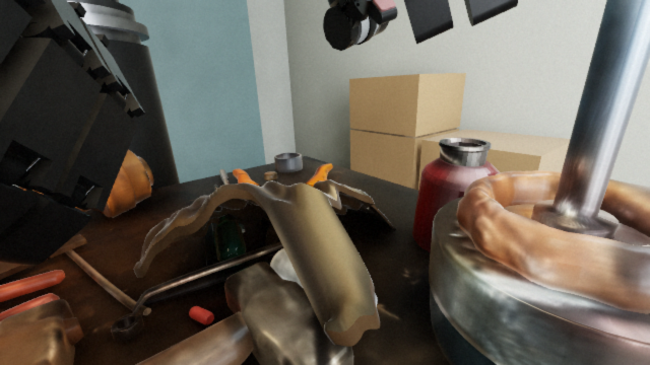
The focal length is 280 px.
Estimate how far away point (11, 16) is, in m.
0.100
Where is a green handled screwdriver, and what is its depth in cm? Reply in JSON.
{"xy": [234, 247], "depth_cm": 22.0}
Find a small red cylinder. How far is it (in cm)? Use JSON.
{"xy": [195, 313], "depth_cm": 17.5}
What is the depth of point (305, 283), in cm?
14.8
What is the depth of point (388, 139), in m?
1.558
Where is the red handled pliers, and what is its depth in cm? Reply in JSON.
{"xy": [10, 287], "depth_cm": 19.6}
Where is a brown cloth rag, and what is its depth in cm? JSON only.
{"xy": [343, 317], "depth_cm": 12.8}
